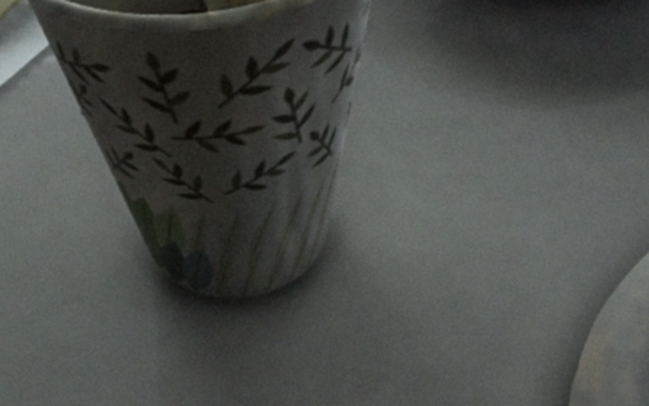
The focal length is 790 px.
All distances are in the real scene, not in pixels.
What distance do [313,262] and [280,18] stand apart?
4.48 inches

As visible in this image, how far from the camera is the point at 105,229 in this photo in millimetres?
263

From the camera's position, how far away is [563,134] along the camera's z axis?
0.292 meters

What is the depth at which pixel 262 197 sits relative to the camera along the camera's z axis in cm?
20.0

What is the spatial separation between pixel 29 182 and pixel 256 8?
163 mm

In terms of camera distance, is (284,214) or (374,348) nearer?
(284,214)

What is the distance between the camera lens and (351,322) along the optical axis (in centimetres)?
24.0

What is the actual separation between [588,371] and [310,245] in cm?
8.0

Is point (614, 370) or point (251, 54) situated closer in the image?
point (251, 54)

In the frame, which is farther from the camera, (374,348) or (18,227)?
(18,227)

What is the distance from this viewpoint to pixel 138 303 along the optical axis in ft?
0.796

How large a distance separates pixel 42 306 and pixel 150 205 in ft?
0.210

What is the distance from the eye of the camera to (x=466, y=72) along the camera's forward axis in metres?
0.315

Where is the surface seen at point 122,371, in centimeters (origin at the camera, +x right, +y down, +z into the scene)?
(-6.0, 5.0, 22.6)

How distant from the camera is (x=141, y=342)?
233mm

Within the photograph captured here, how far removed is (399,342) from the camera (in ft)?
0.772

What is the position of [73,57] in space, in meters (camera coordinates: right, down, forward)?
(-0.056, -0.032, 0.169)

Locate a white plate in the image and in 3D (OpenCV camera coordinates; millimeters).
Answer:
[642, 377], at (77, 44, 210)
